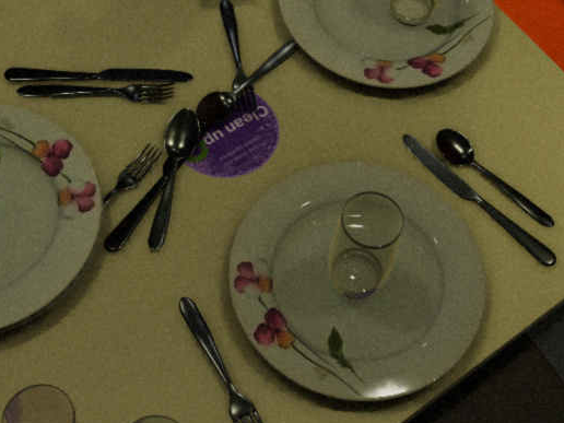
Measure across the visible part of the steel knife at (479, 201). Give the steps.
True size ~ 22.3 cm
Endpoints: (402, 138), (554, 263)
Size in pixels = sqrt((554 - 402)**2 + (263 - 138)**2) = 197 px
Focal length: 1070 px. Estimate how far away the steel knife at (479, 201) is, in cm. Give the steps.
Distance from the camera = focal length * true size / size in pixels = 1070 * 22.3 / 197 = 121.1 cm
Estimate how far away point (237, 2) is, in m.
1.344
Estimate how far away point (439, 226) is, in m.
1.174
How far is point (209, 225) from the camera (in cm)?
117.1
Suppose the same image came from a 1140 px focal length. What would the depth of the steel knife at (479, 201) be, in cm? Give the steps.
Distance from the camera = focal length * true size / size in pixels = 1140 * 22.3 / 197 = 129.0 cm
